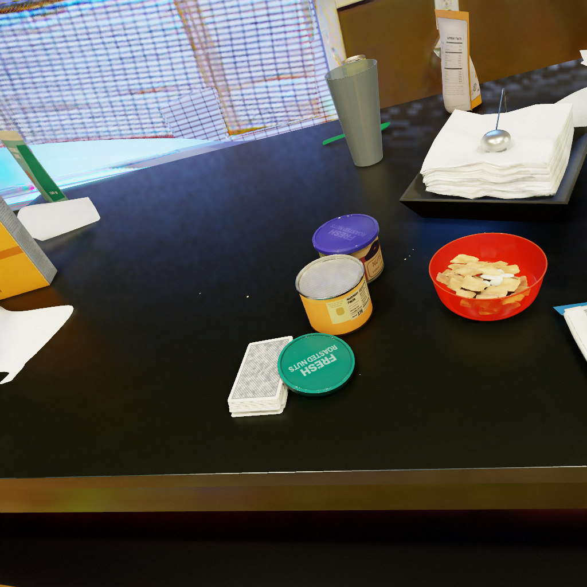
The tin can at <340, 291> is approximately 3.1 inches in width.
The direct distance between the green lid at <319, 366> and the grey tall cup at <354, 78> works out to 20.8 inches.
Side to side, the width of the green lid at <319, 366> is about 3.4 inches.
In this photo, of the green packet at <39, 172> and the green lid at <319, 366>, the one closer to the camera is the green lid.
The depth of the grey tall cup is 30.3 inches.
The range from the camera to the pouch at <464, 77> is 35.1 inches.
